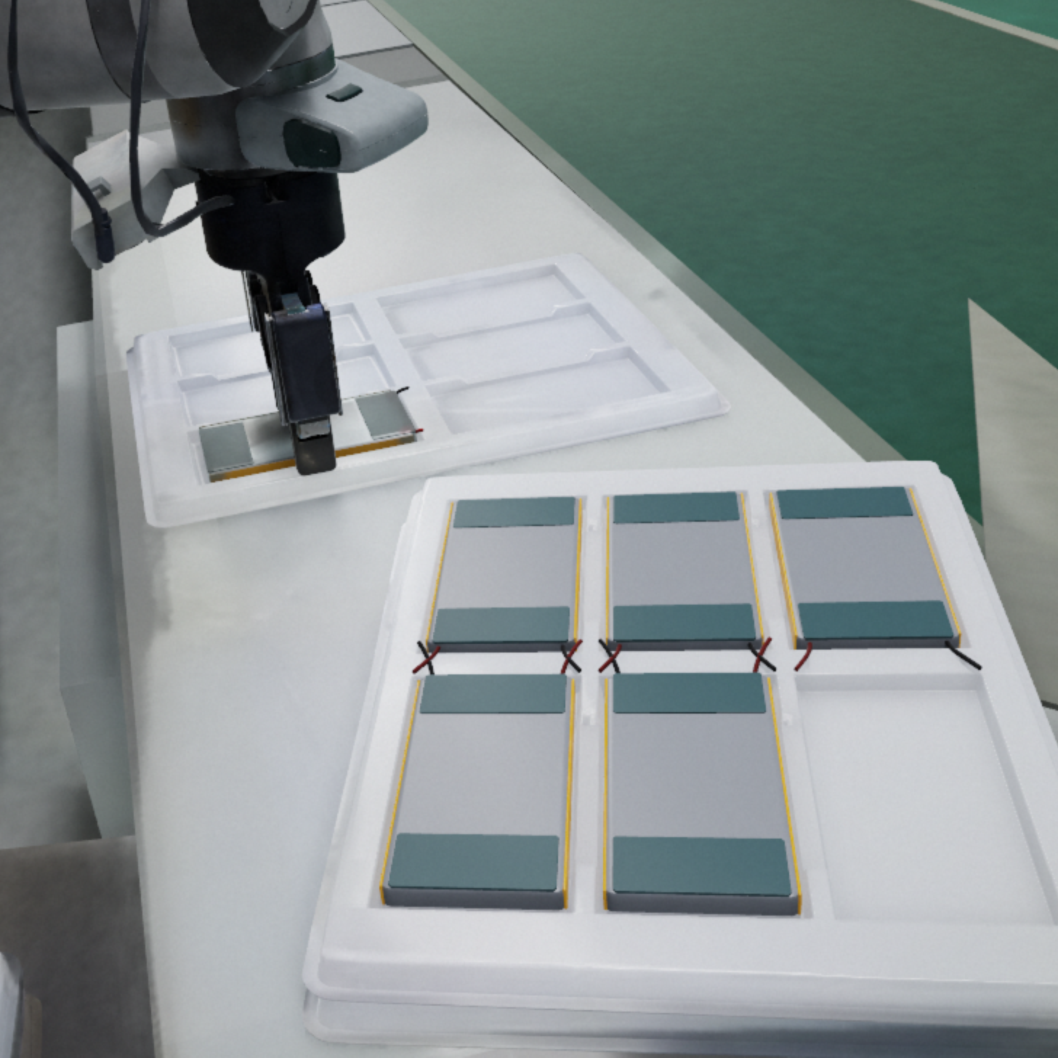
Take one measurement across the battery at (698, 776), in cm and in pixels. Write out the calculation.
Physical span: about 6.4 cm
Opposite edges: (604, 778), (784, 775)
Span in the image = sqrt((784 - 604)^2 + (778 - 775)^2) = 180 px
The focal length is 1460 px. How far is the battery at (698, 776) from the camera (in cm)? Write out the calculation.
Depth = focal length * physical span / span in the image = 1460 * 6.4 / 180 = 51.9 cm
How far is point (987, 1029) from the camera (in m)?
0.446
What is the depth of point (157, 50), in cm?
60.6
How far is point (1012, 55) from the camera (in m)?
1.365
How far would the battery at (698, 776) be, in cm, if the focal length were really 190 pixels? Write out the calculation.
Depth = focal length * physical span / span in the image = 190 * 6.4 / 180 = 6.8 cm
